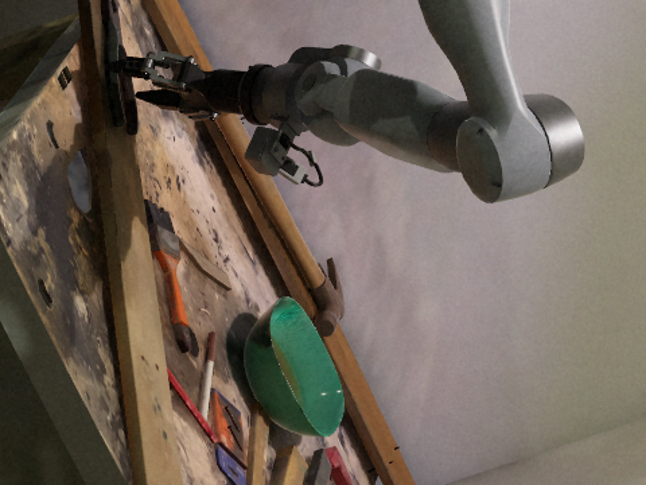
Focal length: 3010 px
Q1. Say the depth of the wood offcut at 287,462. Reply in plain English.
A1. In camera coordinates, the wood offcut at 287,462 has a depth of 357 centimetres.

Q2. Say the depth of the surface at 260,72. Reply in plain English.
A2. In camera coordinates, the surface at 260,72 has a depth of 335 centimetres.

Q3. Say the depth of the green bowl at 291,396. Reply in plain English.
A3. In camera coordinates, the green bowl at 291,396 has a depth of 356 centimetres.

